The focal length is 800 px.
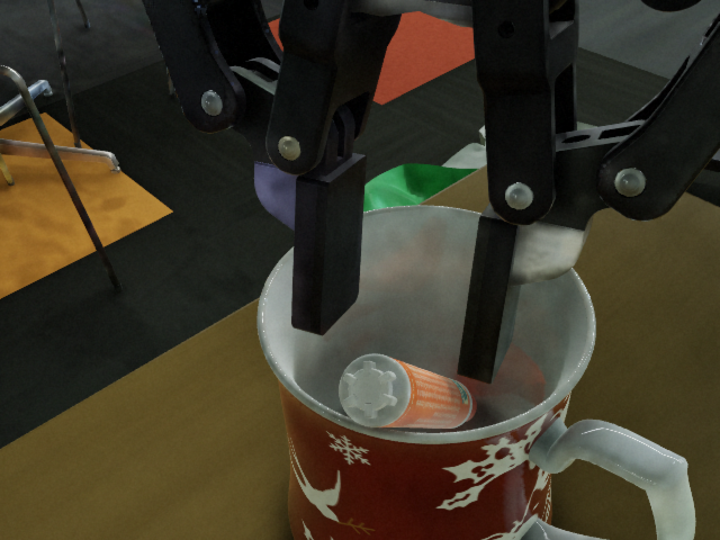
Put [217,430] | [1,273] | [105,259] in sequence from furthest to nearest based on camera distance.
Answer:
1. [1,273]
2. [105,259]
3. [217,430]

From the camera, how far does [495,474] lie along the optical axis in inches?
8.10

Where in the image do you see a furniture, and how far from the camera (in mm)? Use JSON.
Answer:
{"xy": [111, 161], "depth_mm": 1788}

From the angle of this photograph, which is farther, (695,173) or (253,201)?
(253,201)

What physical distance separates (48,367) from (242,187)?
587mm

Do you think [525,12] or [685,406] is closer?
[525,12]

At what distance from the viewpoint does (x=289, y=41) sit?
5.81 inches

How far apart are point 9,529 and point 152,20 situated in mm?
200

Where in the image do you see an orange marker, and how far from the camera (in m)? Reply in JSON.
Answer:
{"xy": [394, 401], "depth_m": 0.172}

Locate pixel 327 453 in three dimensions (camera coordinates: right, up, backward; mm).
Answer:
(-8, -49, -211)

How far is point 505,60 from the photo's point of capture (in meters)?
0.133

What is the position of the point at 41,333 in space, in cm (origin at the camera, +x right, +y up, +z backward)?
(-57.1, -11.4, -142.8)

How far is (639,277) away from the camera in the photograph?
0.366m

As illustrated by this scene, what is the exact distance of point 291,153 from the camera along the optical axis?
16.0 cm

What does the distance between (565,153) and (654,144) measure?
17mm

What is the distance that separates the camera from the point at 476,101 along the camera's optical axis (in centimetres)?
198.7

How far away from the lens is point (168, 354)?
0.340 metres

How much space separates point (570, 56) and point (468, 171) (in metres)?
1.195

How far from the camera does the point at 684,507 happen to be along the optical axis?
0.614 ft
